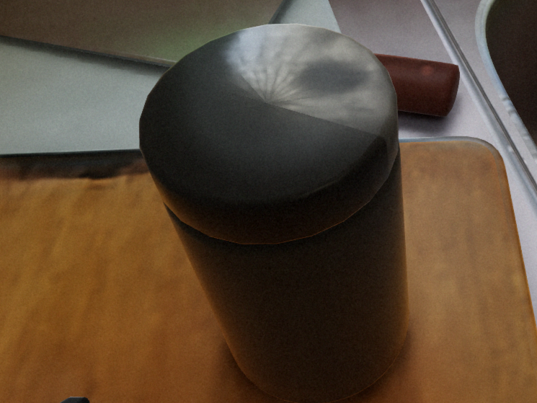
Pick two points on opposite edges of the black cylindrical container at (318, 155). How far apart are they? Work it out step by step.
Actual size ~ 5.6 cm
Edges: (188, 258), (400, 166)
Size in the image = sqrt((400 - 188)**2 + (258 - 166)**2) = 231 px
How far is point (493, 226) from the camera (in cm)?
26.9
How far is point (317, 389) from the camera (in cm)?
21.5
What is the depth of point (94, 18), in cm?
40.9
